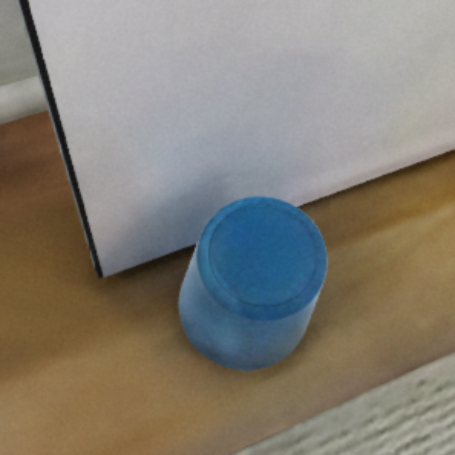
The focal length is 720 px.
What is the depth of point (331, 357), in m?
0.406
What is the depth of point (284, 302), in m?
0.324
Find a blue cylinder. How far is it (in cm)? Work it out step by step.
Position in the image: (252, 299)
Endpoints: (191, 260), (314, 306)
Size in pixels = √((314 − 191)² + (306 − 260)²) = 131 px
Actual size ≈ 6.2 cm
Depth = focal length × actual size / size in pixels = 720 × 6.2 / 131 = 34.1 cm
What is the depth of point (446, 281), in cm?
43.0
